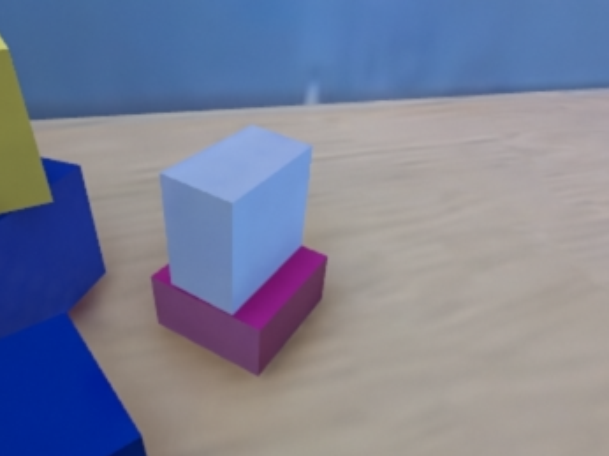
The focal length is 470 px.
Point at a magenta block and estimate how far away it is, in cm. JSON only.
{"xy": [185, 314], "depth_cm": 10.8}
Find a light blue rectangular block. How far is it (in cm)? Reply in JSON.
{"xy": [236, 201], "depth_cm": 8.3}
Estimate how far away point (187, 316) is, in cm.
10.8
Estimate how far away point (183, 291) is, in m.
0.10
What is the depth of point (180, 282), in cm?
10.2
